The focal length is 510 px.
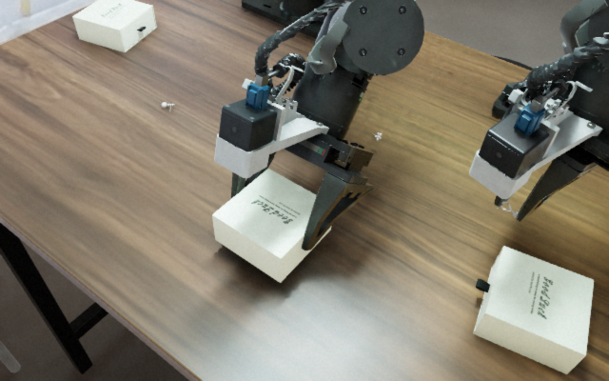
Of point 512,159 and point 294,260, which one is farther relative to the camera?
point 294,260

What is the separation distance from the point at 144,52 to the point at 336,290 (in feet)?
1.484

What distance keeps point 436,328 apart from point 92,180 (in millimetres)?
374

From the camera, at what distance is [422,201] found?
1.763 feet

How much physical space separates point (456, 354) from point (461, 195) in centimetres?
18.6

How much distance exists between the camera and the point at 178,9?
0.794 meters

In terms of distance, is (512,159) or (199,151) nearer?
(512,159)

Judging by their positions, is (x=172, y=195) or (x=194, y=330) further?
(x=172, y=195)

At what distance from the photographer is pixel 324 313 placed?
0.440 m

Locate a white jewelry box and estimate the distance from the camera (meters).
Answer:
(535, 329), 0.401 meters

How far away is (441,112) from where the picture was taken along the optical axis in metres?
0.644

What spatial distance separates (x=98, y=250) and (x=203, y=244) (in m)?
0.096

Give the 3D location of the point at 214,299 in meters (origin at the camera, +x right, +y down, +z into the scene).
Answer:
(-0.079, 0.096, 0.445)

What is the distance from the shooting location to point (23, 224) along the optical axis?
49.1 centimetres

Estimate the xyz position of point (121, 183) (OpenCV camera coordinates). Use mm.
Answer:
(-193, -8, 534)

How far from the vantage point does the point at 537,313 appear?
16.16 inches

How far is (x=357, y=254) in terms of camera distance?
19.11 inches

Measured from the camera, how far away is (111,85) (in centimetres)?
65.1
